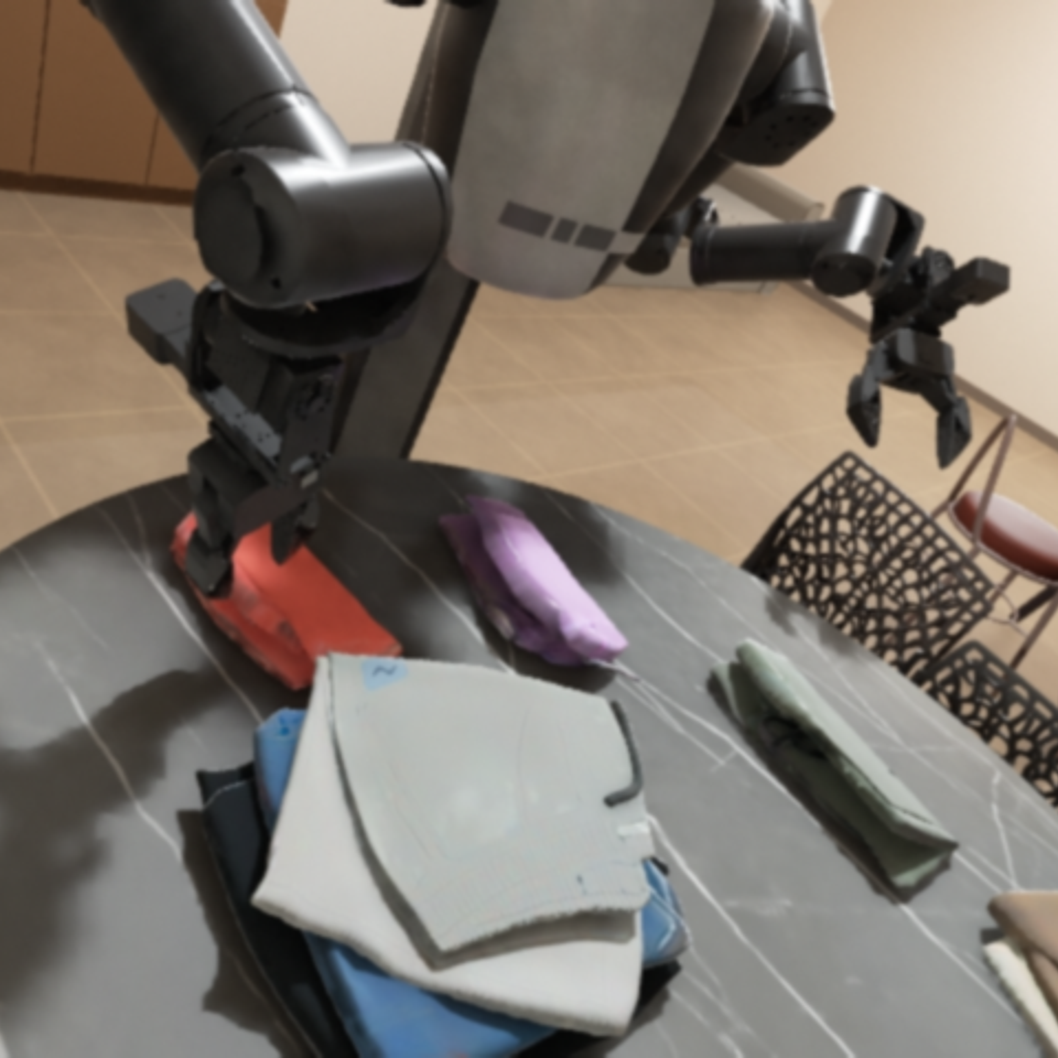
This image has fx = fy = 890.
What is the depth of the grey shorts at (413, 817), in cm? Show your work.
Actual size ≈ 25.7 cm
Opposite edges: (286, 784), (645, 879)
Size in the image = √((645 - 286)² + (879 - 784)²) = 371 px
Depth = focal length · actual size / size in the image = 890 · 25.7 / 371 = 61.7 cm
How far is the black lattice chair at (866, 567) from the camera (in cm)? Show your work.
Actual size ≈ 36.9 cm
Opposite edges: (789, 503), (945, 633)
Size in the image = √((945 - 789)² + (633 - 503)²) = 203 px
Depth = focal length · actual size / size in the image = 890 · 36.9 / 203 = 161.8 cm
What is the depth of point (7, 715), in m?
0.648
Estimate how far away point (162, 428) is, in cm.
234.1
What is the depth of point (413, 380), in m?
1.255
